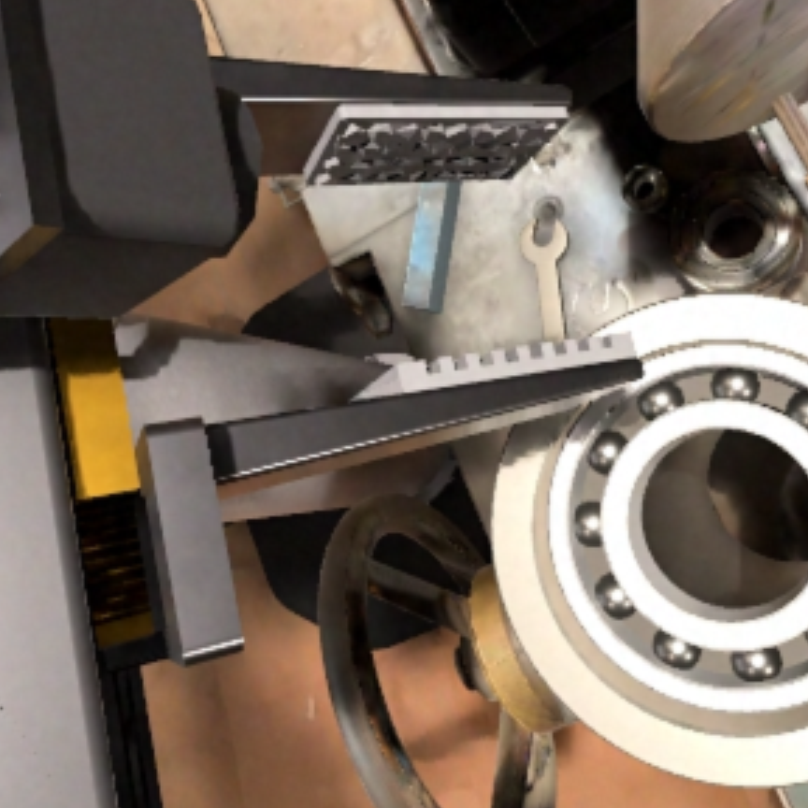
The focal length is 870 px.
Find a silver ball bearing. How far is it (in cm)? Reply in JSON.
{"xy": [596, 489], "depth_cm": 18.2}
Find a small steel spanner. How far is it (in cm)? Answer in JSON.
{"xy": [551, 324], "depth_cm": 37.0}
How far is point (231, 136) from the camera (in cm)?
7.8
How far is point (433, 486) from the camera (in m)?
1.115
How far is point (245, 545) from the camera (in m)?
1.252
